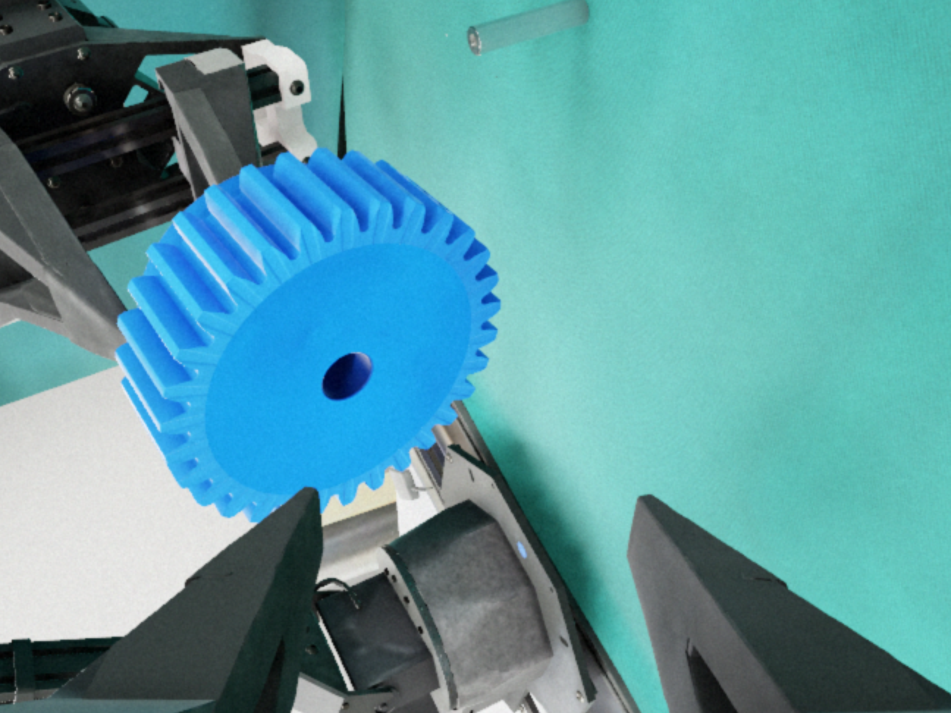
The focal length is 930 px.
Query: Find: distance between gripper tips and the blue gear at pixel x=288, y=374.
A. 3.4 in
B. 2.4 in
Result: A.
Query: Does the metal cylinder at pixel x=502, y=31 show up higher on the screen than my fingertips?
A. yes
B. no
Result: A.
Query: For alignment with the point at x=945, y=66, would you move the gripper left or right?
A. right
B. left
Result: A.
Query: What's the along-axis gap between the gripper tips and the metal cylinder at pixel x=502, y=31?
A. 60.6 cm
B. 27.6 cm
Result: B.
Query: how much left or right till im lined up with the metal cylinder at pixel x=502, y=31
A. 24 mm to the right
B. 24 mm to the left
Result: A.
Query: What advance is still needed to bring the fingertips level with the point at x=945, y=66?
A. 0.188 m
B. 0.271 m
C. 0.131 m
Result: C.
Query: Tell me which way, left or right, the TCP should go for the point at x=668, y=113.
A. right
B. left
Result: A.
